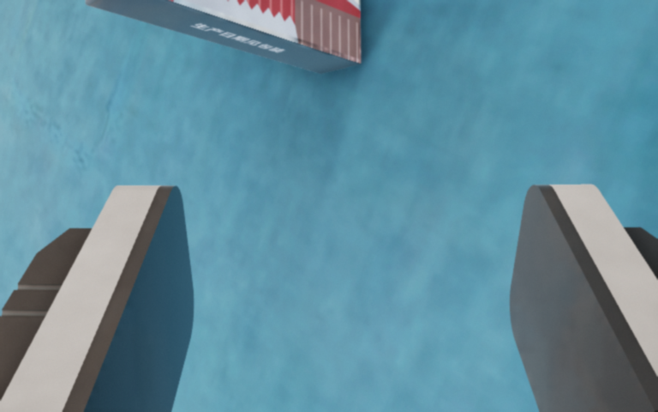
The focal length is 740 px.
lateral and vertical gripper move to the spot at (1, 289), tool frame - Left: 19.5 cm, down: 21.4 cm.
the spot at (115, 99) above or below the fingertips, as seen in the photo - Above.
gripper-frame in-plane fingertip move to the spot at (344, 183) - Right: 0.3 cm, down: 7.6 cm.
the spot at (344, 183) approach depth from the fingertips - 15.5 cm.
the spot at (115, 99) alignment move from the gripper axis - Left: 10.8 cm, down: 9.2 cm.
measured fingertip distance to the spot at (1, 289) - 39.8 cm.
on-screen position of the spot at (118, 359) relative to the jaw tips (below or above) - Below.
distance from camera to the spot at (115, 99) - 36.3 cm.
